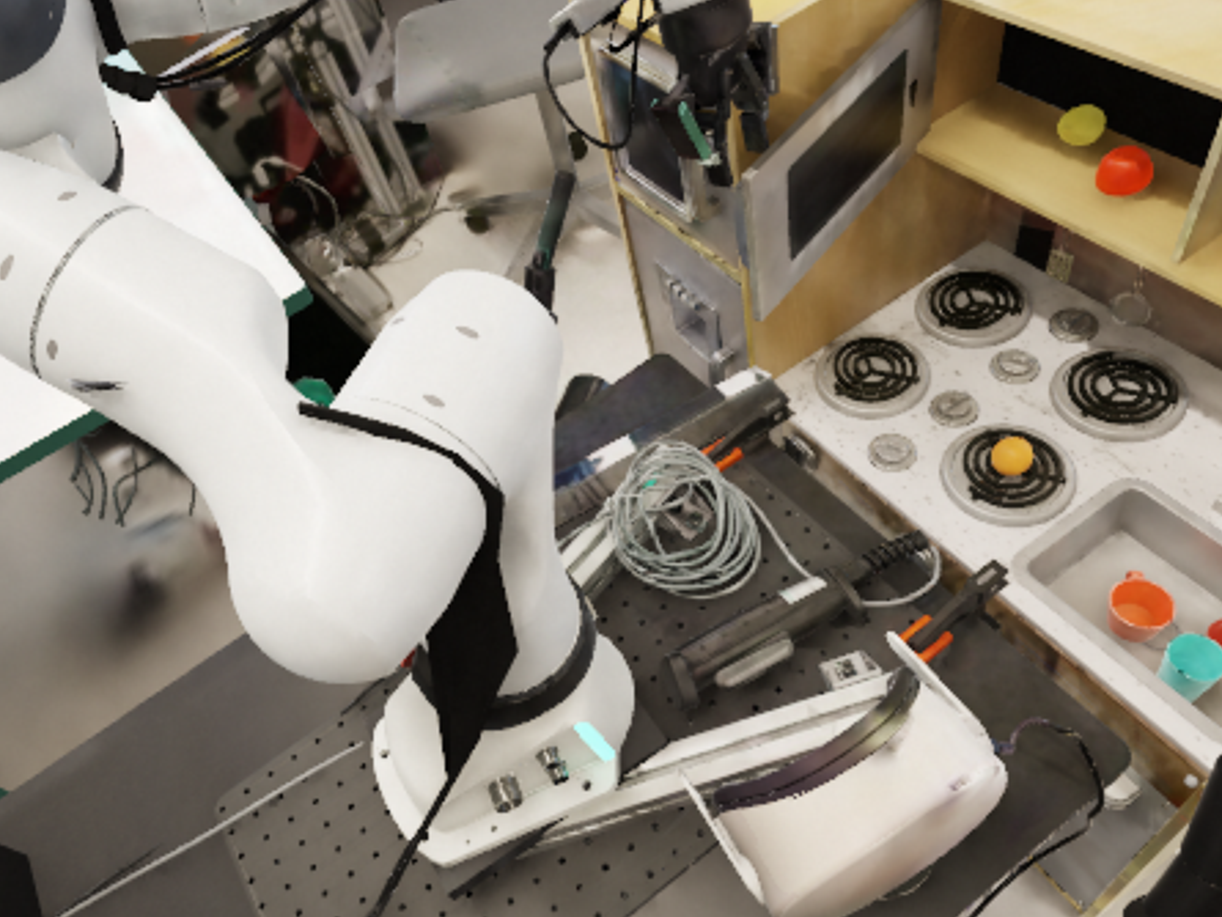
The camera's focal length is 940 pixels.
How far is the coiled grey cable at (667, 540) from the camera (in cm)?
90.4
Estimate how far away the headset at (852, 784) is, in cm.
62.1
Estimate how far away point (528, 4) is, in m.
2.079
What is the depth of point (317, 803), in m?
0.837
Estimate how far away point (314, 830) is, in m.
0.814
